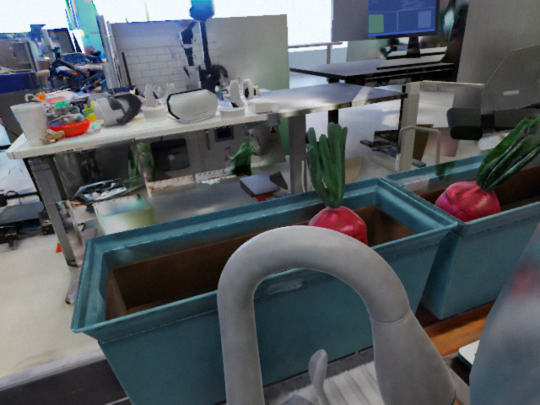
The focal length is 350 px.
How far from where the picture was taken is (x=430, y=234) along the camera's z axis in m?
0.253

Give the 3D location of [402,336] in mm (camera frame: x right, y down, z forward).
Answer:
(61, 62, 161)

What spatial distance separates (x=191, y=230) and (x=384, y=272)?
0.177 meters

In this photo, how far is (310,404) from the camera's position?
0.252 m

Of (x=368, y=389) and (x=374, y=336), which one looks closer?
(x=374, y=336)

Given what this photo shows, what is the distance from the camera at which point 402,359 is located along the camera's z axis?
163 millimetres

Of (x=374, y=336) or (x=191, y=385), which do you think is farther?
(x=191, y=385)

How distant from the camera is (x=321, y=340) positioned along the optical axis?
27.5 centimetres

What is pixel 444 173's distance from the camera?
0.362 meters

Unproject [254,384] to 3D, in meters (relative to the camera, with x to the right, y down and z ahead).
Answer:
(-0.009, 0.107, 0.206)

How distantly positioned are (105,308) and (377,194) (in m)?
0.247

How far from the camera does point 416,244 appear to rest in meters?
0.257

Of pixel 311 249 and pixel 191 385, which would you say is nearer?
pixel 311 249

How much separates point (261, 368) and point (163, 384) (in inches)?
2.86

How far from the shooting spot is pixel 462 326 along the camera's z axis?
0.382 m

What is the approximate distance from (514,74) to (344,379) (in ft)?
4.952

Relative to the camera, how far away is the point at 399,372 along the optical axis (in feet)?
0.543
